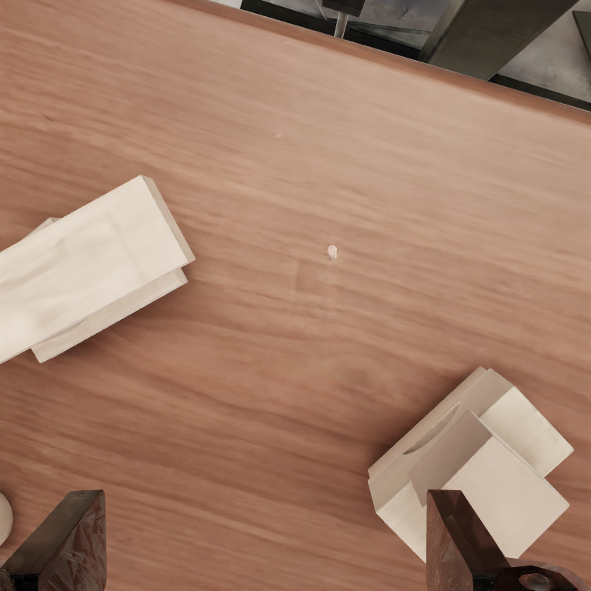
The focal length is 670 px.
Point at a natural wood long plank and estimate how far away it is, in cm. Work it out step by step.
Location: (137, 215)
Endpoints: (51, 224), (98, 311)
Span in the image = √((98 - 51)² + (311 - 224)²) = 99 px
Physical span ≈ 2.9 cm
Distance = focal length · physical span / span in the image = 670 · 2.9 / 99 = 19.6 cm
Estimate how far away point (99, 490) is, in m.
0.139
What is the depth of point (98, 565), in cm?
13.6
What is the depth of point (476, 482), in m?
0.188
